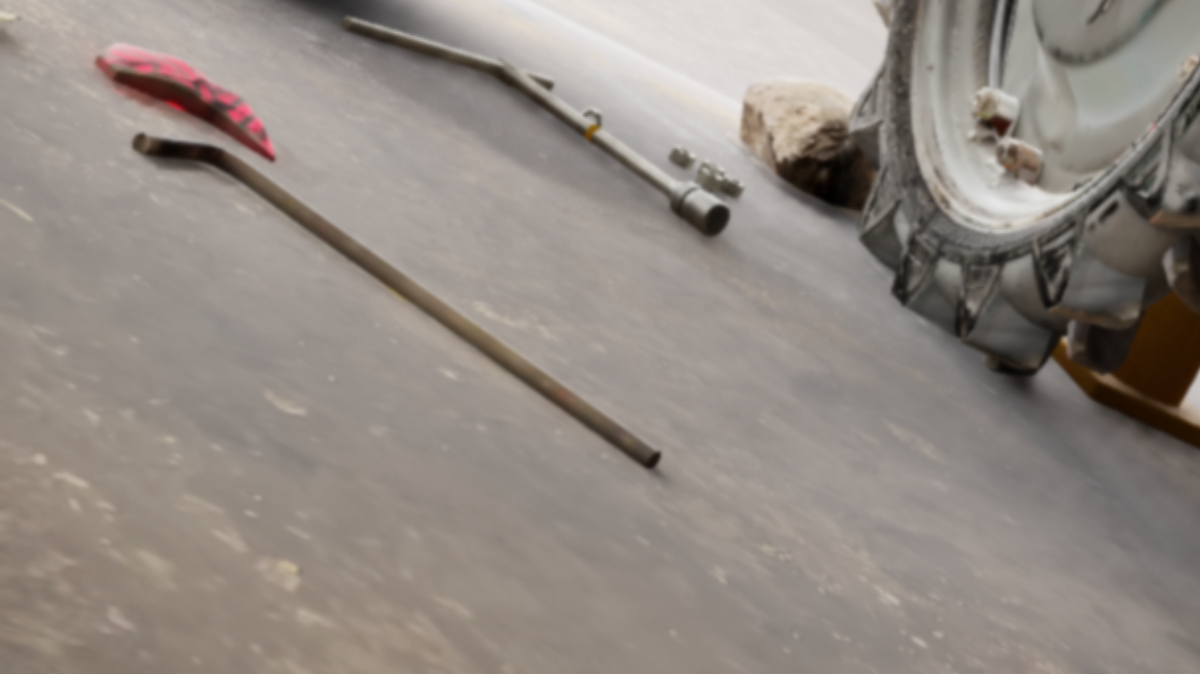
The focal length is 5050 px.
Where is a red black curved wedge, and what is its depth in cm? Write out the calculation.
Position in the image: (155, 70)
Edges: (107, 49), (266, 130)
Size in the image = √((266 − 107)² + (130 − 49)²) = 178 px
True size ≈ 13.1 cm
Depth = focal length × true size / size in the image = 5050 × 13.1 / 178 = 371.7 cm
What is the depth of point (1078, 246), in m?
4.131
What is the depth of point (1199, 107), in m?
4.033
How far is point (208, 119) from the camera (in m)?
3.668
